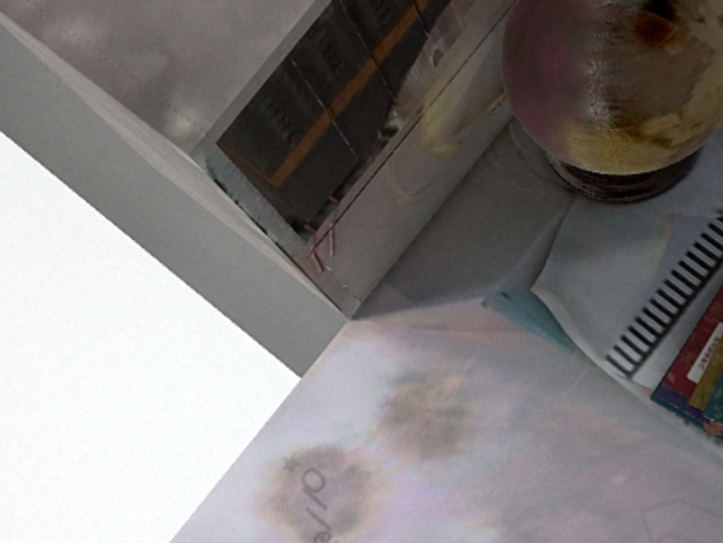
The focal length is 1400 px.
1. How far are the low bookshelf at column 467, row 103 and pixel column 124, row 160 from each other? (in m) Just the number.
1.13
2. Camera distance of the low bookshelf at column 467, row 103? (in m) Just the number.
1.26
3. How far is the globe at column 661, row 24 located from pixel column 345, row 94? (in m) Just the number.
0.24
4. Not the pixel distance, the real one: how far is pixel column 276, row 281 from pixel column 677, row 316? (in m) Just the number.
0.97
